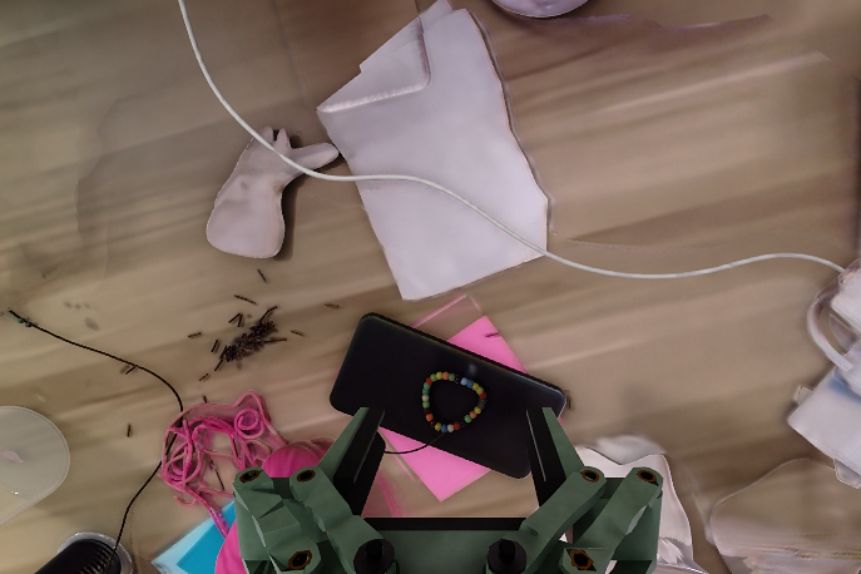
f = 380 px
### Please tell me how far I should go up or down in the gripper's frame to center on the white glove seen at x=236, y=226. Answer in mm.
up by 98

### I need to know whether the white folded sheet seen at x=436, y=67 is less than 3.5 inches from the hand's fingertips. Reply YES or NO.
NO.

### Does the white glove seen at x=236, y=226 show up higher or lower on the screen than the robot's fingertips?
Higher.

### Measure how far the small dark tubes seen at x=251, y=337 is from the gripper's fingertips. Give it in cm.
17.6

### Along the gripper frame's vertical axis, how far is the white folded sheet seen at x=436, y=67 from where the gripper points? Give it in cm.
up by 20.2

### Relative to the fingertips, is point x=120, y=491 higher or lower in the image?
Lower.

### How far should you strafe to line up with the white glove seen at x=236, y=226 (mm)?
left by 147

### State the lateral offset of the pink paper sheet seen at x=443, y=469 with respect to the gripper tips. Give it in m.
left by 0.015

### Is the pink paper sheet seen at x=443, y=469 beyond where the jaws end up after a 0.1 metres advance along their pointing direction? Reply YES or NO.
NO.

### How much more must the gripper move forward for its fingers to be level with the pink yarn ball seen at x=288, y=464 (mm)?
51

